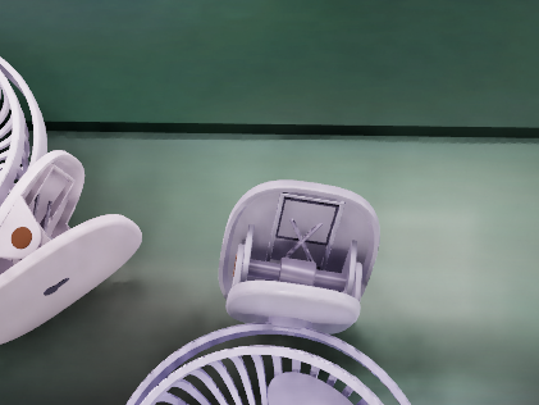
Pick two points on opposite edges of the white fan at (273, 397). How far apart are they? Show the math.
Actual size ~ 12.7 cm
Opposite edges: (130, 397), (407, 397)
Apparent size = 407 - 130 = 277 px
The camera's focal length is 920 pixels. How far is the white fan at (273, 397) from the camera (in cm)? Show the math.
Depth = focal length * actual size / apparent size = 920 * 12.7 / 277 = 42.2 cm
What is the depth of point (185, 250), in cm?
52.0
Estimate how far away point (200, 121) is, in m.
0.534
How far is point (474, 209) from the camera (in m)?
0.509
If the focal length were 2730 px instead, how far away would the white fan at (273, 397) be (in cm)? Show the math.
Depth = focal length * actual size / apparent size = 2730 * 12.7 / 277 = 125.2 cm
